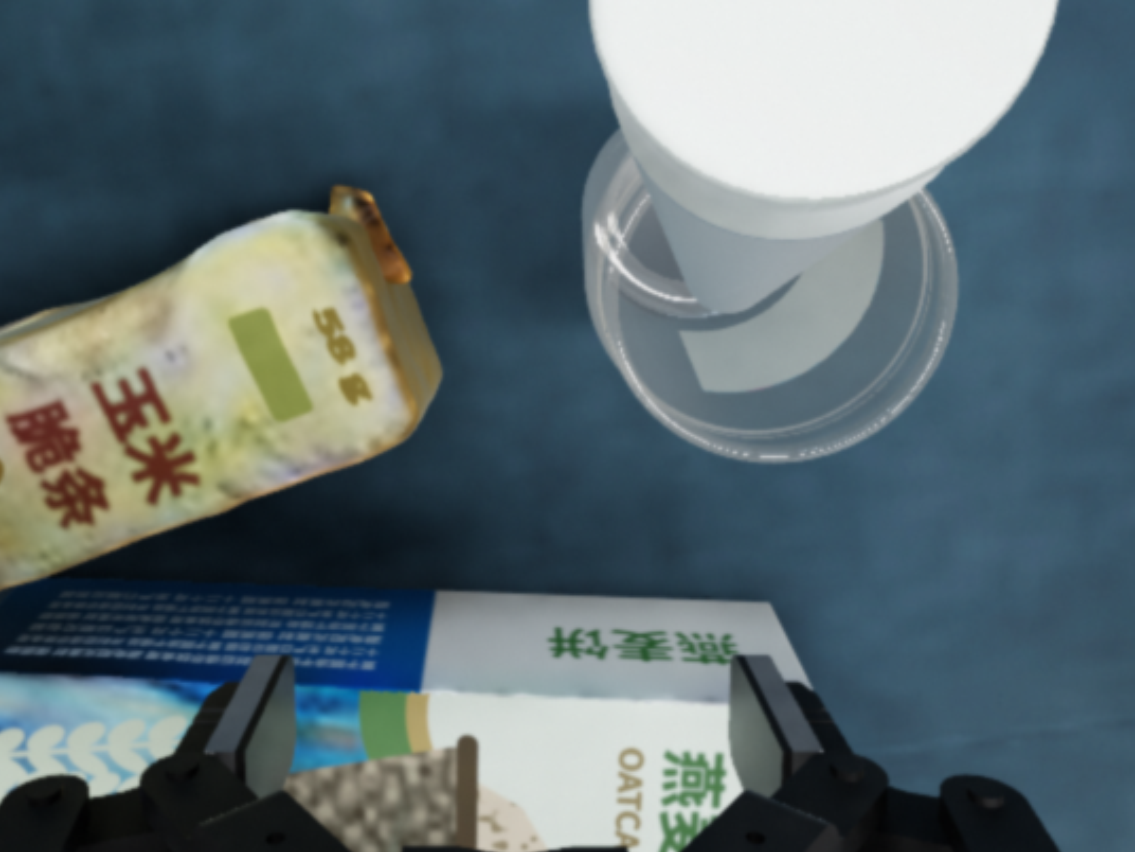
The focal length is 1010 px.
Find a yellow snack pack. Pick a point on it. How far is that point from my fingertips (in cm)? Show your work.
Where the fingertips would meet: at (512, 685), depth ~ 20.5 cm
Yellow snack pack: at (295, 365), depth ~ 22.2 cm
Ahead = object depth - fingertip depth = 22.2 - 20.5 = 1.7 cm
Right of the fingertips ~ -4.7 cm
Down from the fingertips ~ -6.4 cm
Total distance = sqrt(ahead**2 + right**2 + down**2) = sqrt(1.7**2 + (-4.7)**2 + (-6.4)**2) = 8.1 cm
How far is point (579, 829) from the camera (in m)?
0.241
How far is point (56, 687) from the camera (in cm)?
24.2
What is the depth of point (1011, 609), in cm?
27.5
